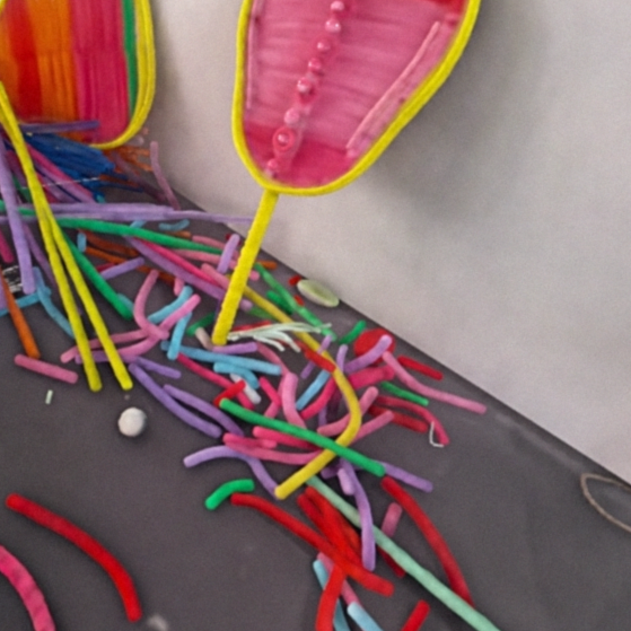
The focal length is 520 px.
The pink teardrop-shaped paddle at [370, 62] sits 306 mm from the camera.
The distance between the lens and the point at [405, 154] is 348 mm.
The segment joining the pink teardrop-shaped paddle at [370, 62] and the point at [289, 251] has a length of 168 mm.
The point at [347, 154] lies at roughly 318 mm from the camera.
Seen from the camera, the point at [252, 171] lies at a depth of 335 mm.
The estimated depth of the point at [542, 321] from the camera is 358 mm.
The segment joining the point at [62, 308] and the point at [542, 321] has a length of 332 mm.
